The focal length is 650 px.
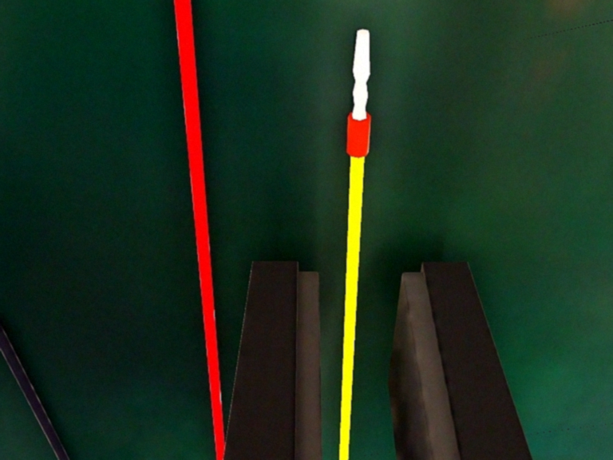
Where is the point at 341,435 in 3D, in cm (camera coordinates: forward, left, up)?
(13.8, -0.7, -4.4)

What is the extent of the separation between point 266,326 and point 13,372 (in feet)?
0.212

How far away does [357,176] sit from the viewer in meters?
0.094

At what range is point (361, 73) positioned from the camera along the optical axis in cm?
8.3

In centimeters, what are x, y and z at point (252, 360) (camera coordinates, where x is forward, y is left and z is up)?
(8.1, 0.7, -1.6)

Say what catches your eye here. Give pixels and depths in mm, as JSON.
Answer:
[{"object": "black wire", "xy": [9, 356], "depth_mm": 120}, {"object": "red wire", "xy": [187, 87], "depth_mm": 84}, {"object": "yellow wire", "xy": [361, 128], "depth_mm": 88}]

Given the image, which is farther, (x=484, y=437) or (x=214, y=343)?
(x=214, y=343)

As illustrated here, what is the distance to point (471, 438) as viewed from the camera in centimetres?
7.3

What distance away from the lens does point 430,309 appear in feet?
0.292

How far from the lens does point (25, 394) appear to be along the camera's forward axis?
0.421ft

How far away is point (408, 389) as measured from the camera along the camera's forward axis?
8.9 centimetres

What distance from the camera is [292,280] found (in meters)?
0.092

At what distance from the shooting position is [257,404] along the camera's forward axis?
0.076m

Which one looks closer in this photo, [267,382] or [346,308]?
[267,382]

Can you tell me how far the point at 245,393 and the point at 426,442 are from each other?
0.072 ft

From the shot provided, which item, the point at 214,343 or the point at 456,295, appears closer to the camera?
the point at 456,295

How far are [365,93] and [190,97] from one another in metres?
0.023

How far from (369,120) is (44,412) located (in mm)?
93
